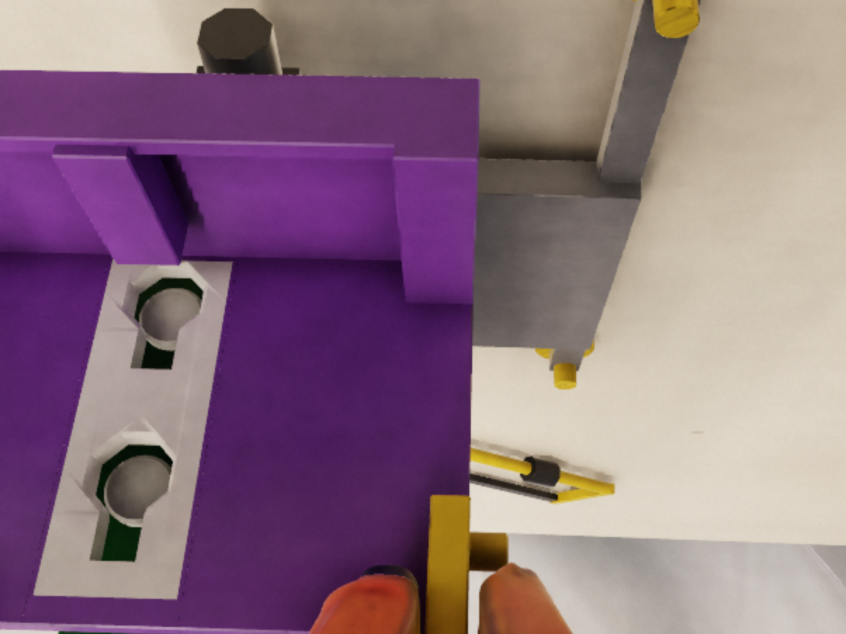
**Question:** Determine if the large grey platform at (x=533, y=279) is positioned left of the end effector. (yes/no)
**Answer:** no

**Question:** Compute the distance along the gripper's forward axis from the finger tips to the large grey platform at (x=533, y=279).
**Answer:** 186 millimetres

